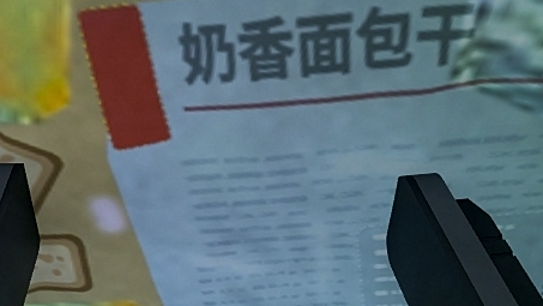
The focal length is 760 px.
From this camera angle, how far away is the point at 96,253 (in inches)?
6.15

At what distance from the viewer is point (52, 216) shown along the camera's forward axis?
0.490ft

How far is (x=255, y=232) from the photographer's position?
153 millimetres

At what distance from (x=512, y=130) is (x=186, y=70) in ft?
0.192

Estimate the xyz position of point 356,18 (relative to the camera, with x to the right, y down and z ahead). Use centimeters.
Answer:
(1.4, -2.2, 12.3)

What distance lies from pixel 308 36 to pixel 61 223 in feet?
0.209

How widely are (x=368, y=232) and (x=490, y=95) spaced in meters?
0.037

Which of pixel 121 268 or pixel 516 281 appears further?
pixel 121 268

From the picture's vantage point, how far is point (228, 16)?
0.123m

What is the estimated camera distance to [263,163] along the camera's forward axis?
0.464ft

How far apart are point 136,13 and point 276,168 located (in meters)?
0.040

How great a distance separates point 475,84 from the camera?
133mm

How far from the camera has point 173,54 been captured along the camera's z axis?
0.127 meters

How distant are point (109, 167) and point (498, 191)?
7.3cm

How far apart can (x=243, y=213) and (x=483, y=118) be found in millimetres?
48

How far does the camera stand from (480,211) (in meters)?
0.140

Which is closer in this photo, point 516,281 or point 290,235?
point 516,281

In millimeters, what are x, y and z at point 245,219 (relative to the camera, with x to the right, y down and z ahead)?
(-5, 13, 151)

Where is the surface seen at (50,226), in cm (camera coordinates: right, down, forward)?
(-4.4, 1.5, 15.1)

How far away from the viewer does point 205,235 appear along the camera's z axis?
0.504 feet

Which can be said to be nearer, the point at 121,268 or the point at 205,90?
the point at 205,90
